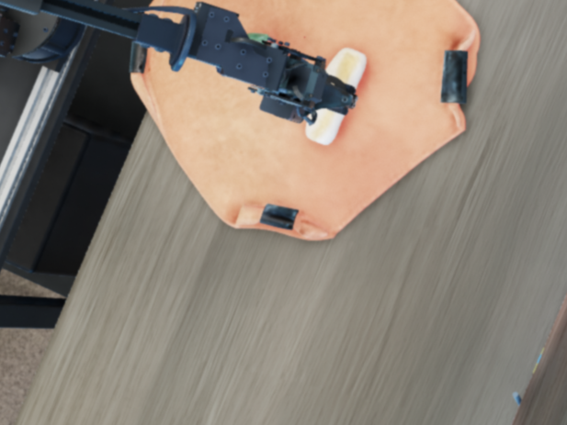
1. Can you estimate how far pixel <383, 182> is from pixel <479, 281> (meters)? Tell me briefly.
approx 0.13 m
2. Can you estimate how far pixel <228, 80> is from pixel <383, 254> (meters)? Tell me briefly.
approx 0.22 m
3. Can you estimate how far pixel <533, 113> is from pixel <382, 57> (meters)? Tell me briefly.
approx 0.15 m
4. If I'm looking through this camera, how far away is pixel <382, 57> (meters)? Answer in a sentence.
It's 1.93 m away.
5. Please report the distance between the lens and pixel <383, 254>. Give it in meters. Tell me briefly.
Roughly 1.92 m.
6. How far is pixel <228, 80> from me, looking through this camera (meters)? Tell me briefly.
Depth: 1.97 m.
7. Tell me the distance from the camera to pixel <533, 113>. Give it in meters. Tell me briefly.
1.90 m, roughly.
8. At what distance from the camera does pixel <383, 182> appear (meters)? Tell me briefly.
Roughly 1.92 m.
